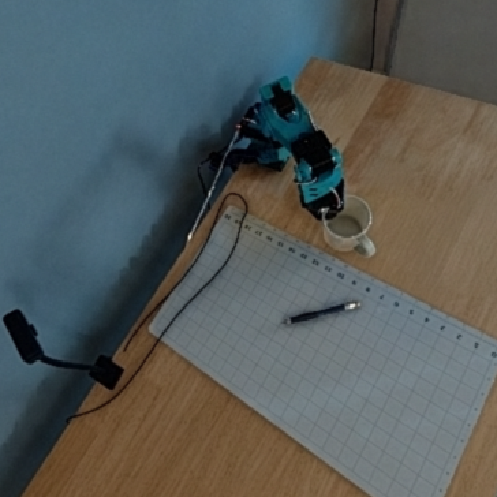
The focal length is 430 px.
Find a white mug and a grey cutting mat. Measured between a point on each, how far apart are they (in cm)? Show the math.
White mug: pixel (358, 212), depth ≈ 76.0 cm
Grey cutting mat: pixel (385, 422), depth ≈ 67.0 cm
Difference in the image plane ≈ 32.7 cm
Depth difference = 76.0 - 67.0 = 9.0 cm
Distance = sqrt(difference in the image plane^2 + depth difference^2) = sqrt(32.7^2 + 9.0^2) = 33.9 cm
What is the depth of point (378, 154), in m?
0.872
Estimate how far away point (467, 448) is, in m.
0.631
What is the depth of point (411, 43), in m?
1.658
